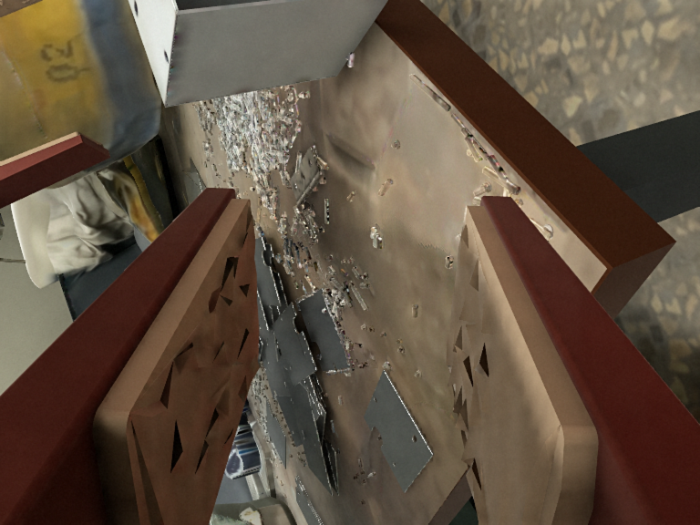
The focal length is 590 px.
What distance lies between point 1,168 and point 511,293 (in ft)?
0.815

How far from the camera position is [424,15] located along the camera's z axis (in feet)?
0.885

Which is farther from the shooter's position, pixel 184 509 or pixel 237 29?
pixel 237 29

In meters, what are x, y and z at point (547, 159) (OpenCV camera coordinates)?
(0.072, -0.038, 0.214)

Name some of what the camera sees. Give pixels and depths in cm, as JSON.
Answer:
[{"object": "grey metal plate", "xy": [417, 455], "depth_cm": 35.7}]

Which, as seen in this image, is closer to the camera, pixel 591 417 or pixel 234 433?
pixel 591 417

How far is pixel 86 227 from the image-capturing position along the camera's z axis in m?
0.981

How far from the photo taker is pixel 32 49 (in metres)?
0.563

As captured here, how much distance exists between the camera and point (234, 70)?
0.856ft

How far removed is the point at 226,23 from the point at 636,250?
0.167 metres

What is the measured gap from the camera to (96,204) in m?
0.953

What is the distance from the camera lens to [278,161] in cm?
42.1

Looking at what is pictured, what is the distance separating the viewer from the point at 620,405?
3.4cm

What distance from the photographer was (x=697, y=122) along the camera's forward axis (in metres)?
0.351

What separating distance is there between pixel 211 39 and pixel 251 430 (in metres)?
0.713

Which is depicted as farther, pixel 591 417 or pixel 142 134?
pixel 142 134

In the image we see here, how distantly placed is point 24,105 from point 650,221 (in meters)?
0.596

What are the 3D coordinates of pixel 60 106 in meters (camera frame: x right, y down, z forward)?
(-0.298, -0.161, 0.603)
